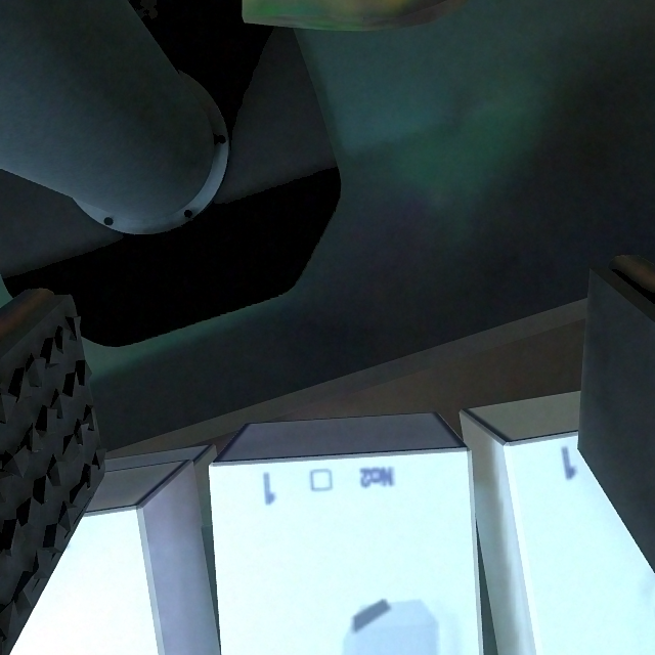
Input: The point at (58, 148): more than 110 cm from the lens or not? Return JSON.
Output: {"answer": false}
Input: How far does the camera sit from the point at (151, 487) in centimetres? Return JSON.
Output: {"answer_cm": 15}
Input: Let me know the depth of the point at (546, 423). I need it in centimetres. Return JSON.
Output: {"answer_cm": 14}
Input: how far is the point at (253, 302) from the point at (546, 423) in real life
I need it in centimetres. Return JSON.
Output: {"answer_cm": 79}
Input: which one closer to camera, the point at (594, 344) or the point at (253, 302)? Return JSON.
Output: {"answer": "point at (594, 344)"}
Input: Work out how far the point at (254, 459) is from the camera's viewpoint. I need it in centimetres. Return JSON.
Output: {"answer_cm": 13}
